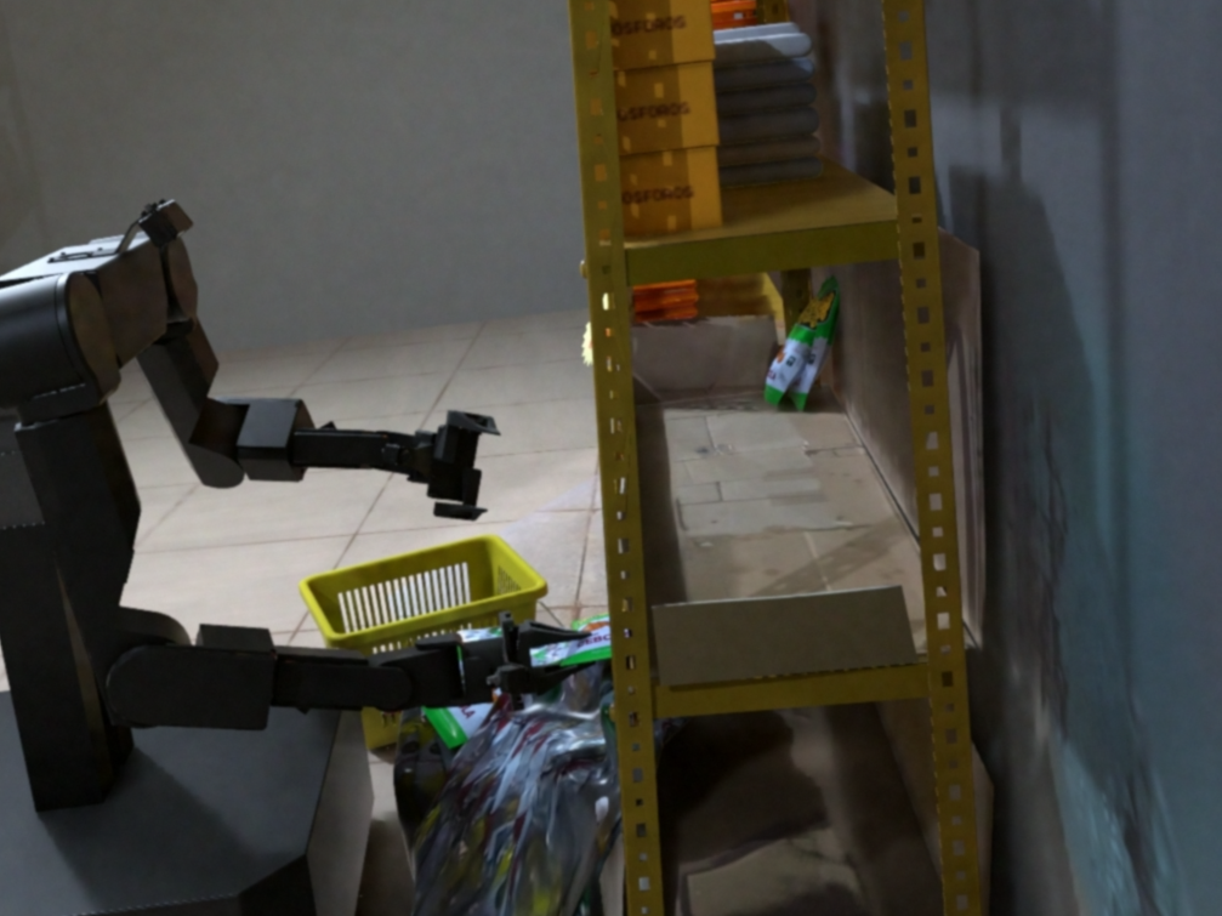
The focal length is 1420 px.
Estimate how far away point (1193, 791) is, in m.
0.743
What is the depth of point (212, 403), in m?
2.084
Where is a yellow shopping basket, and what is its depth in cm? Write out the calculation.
Pixel: (319, 597)
Opposite edges: (313, 619), (536, 572)
Size in pixels = √((536 - 313)² + (619 - 572)²) = 228 px
Real size ≈ 36.6 cm
Depth = focal length · real size / size in pixels = 1420 · 36.6 / 228 = 227.9 cm
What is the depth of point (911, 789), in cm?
154.4
